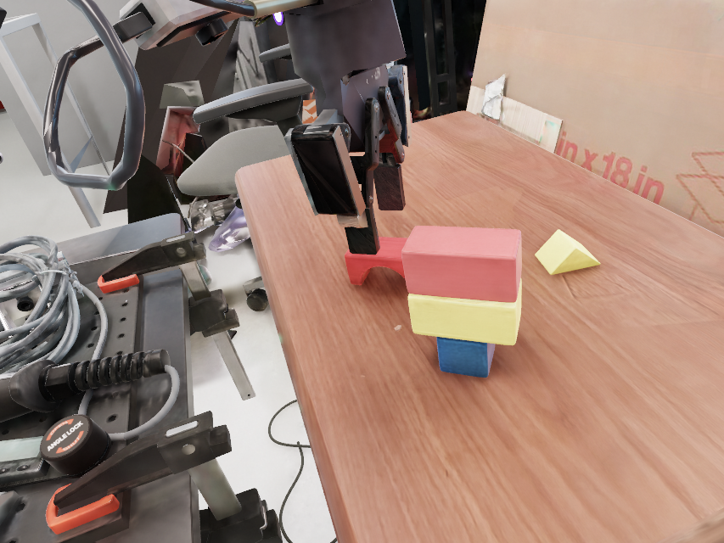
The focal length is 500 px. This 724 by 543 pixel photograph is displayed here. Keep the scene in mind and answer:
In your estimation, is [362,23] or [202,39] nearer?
[362,23]

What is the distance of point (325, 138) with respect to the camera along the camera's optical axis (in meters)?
0.272

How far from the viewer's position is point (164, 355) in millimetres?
391

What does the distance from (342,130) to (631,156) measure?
0.339 m

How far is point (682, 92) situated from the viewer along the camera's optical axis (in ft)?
1.370

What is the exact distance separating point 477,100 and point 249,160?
2.359 feet

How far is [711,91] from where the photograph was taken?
0.393m

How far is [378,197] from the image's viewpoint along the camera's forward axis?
0.399 m

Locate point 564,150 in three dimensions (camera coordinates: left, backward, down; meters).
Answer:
(-0.234, -0.566, -0.140)

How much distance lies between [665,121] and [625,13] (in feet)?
0.392

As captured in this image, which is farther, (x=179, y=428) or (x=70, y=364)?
(x=70, y=364)

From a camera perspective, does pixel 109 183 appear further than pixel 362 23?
No

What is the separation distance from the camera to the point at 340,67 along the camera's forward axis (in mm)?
282

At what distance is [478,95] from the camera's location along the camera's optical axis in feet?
2.369

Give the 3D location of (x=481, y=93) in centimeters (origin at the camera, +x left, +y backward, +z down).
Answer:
(-17.4, -71.4, -25.7)

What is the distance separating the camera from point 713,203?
399mm
